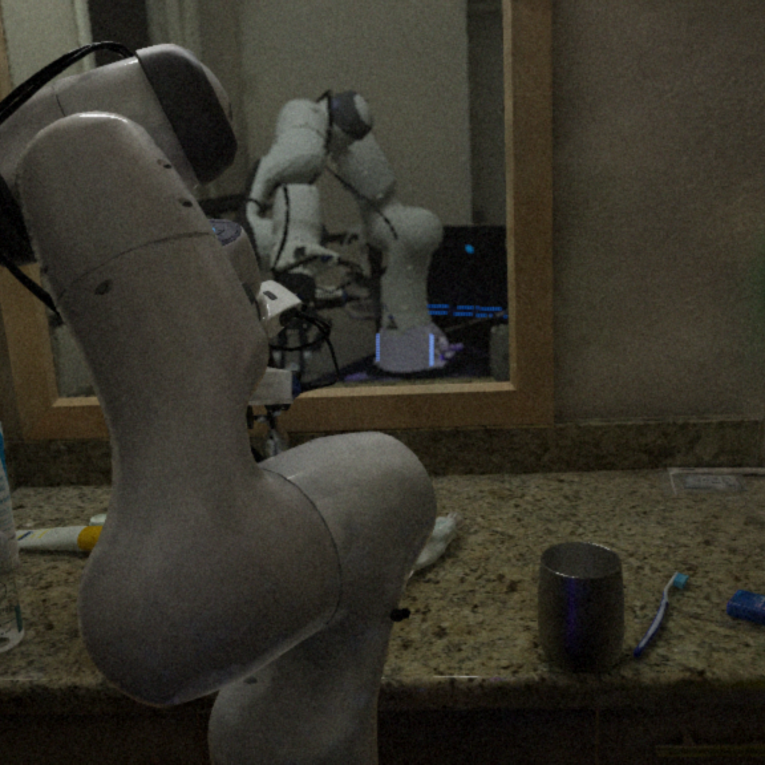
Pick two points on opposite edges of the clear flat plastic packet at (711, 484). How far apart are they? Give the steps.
Real size ≈ 11.8 cm
Opposite edges: (661, 484), (746, 484)
Apparent size = 746 - 661 = 85 px
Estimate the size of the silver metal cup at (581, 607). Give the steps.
Real size ≈ 13.1 cm
Opposite edges: (581, 541), (581, 674)
Apparent size = 674 - 541 = 133 px
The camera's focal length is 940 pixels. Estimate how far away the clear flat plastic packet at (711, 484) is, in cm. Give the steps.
Distance = focal length · real size / apparent size = 940 · 11.8 / 85 = 130.5 cm
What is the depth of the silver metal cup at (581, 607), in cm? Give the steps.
Distance = focal length · real size / apparent size = 940 · 13.1 / 133 = 92.6 cm
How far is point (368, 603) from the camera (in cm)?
58.3
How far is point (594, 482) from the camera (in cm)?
140.5
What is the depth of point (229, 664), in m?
0.499
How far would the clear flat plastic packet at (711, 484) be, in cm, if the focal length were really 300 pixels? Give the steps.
Distance = focal length · real size / apparent size = 300 · 11.8 / 85 = 41.6 cm
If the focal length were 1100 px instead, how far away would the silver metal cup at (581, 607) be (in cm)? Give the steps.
Distance = focal length · real size / apparent size = 1100 · 13.1 / 133 = 108.3 cm
